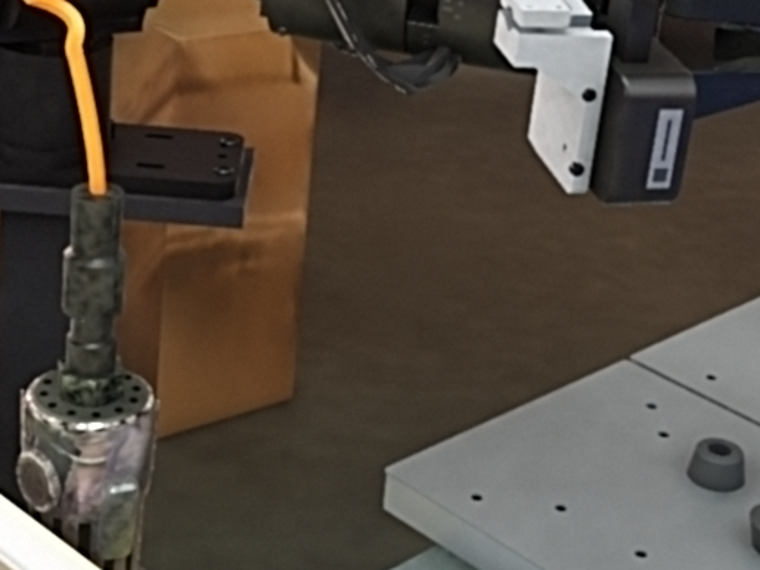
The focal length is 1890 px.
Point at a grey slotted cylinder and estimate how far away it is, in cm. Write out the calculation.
Pixel: (95, 451)
Edge pixels: (34, 381), (151, 391)
Apparent span = √((151 − 34)² + (391 − 381)²) = 117 px
Real span ≈ 4.5 cm
Distance from the camera = focal length × real span / apparent span = 1890 × 4.5 / 117 = 72.7 cm
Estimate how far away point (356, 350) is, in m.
2.412
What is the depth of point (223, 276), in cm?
216.4
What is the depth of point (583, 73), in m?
0.547
